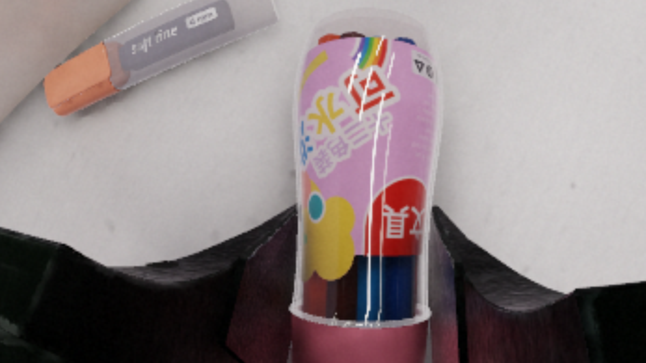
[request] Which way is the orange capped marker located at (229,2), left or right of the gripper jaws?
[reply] left
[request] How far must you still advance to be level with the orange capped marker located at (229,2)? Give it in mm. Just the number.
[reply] 66
